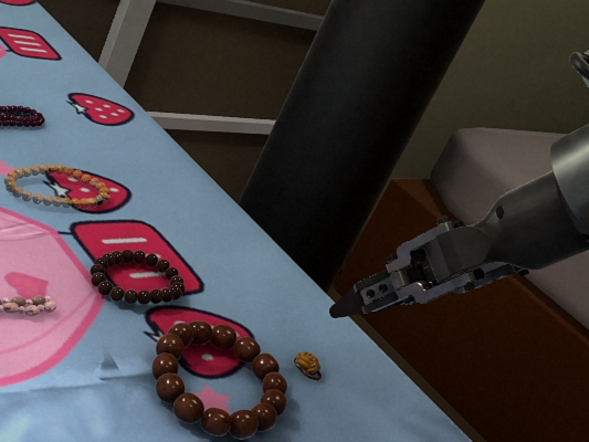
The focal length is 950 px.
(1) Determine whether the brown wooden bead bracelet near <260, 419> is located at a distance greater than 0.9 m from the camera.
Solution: no
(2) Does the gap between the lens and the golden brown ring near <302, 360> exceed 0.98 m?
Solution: no
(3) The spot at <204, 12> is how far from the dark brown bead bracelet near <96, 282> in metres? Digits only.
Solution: 1.06
